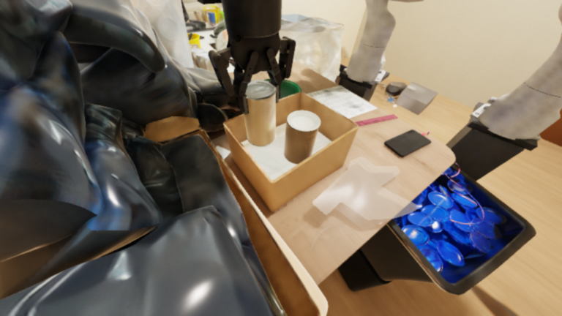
(1) Does the point at (287, 50) lie beyond 5 inches of the camera?
(A) No (B) Yes
Solution: B
(2) Taking the translucent plastic sheet at (347, 191) as the reference, how far behind it is the point at (353, 61) in depth?
(A) 64 inches (B) 8 inches (C) 33 inches (D) 17 inches
Solution: D
(3) Of the point at (79, 12) and the small cardboard box at (334, 153), which has the smaller depth?
(A) the small cardboard box at (334, 153) (B) the point at (79, 12)
Solution: B
(4) Check whether the distance from the camera to the point at (9, 189) exceeds 2.4 inches.
(A) No (B) Yes
Solution: B
